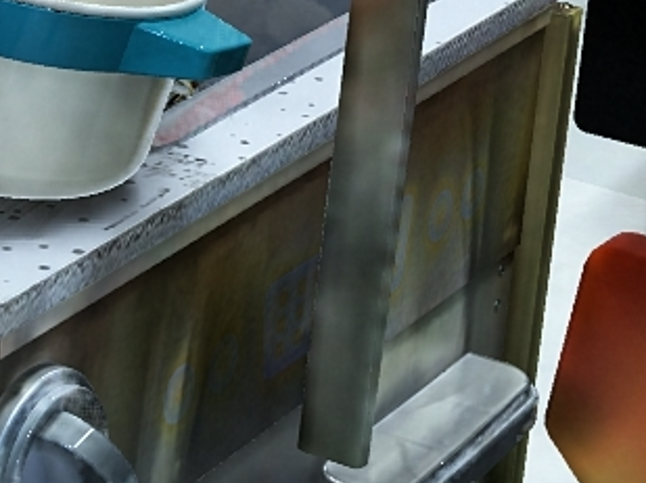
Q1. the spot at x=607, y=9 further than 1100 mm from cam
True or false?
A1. False

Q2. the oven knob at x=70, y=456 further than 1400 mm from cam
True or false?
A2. False

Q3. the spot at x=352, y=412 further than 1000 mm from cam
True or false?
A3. False

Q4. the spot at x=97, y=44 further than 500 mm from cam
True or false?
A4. True

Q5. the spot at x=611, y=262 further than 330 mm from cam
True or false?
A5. True

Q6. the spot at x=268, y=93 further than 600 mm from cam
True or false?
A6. True

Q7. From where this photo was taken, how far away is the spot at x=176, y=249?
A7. Approx. 892 mm

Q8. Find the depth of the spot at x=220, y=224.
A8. Approx. 914 mm

